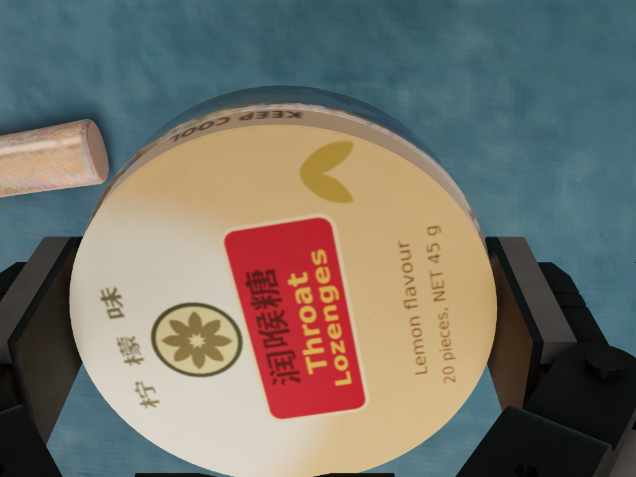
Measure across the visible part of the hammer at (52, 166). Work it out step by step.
Physical size: about 2.6 cm
Endpoints: (47, 127), (55, 189)
Size in pixels = sqrt((55 - 47)^2 + (189 - 127)^2) = 63 px
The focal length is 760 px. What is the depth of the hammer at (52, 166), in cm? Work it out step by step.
Distance from the camera = focal length * physical size / size in pixels = 760 * 2.6 / 63 = 31.4 cm
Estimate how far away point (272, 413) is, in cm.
14.6
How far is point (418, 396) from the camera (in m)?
0.144
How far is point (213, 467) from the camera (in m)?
0.153
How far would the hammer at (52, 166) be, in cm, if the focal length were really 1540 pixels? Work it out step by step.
Distance from the camera = focal length * physical size / size in pixels = 1540 * 2.6 / 63 = 63.6 cm
